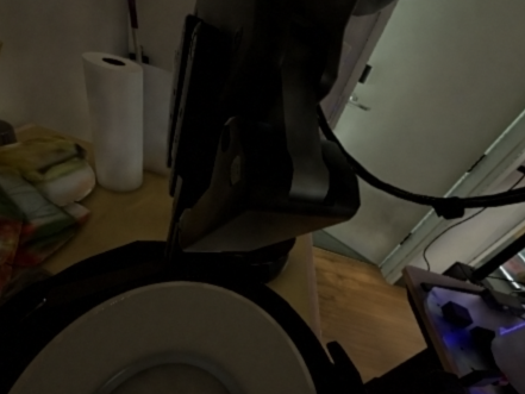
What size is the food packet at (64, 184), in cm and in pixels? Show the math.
Actual size ~ 12.6 cm
Edges: (44, 195), (92, 170)
Apparent size = sqrt((92 - 44)**2 + (195 - 170)**2) = 54 px
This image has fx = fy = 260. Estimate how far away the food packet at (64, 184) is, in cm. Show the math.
Depth = focal length * actual size / apparent size = 260 * 12.6 / 54 = 60.7 cm
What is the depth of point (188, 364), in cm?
33.7
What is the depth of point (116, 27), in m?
1.05
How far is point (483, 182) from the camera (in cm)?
141.1
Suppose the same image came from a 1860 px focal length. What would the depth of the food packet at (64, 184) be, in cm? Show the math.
Depth = focal length * actual size / apparent size = 1860 * 12.6 / 54 = 434.0 cm
